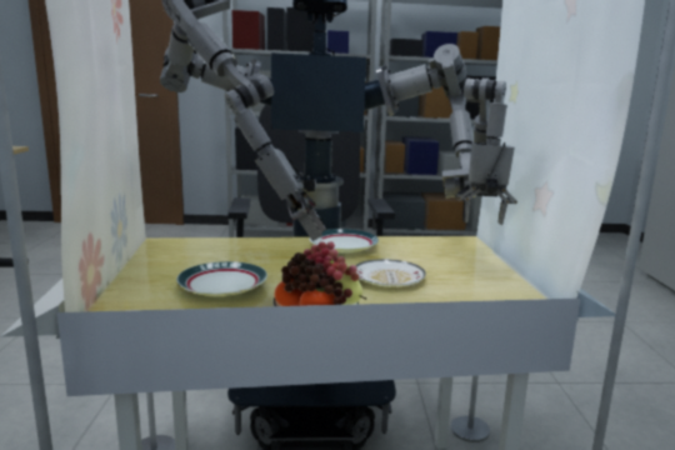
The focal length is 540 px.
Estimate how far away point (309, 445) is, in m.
1.806
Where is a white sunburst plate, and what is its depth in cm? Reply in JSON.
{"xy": [393, 273], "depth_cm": 134.6}
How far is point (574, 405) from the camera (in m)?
2.123
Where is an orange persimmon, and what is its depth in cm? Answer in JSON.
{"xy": [316, 295], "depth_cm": 104.5}
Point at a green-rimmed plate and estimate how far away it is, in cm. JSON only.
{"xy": [245, 275], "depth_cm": 127.7}
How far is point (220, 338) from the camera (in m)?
1.014
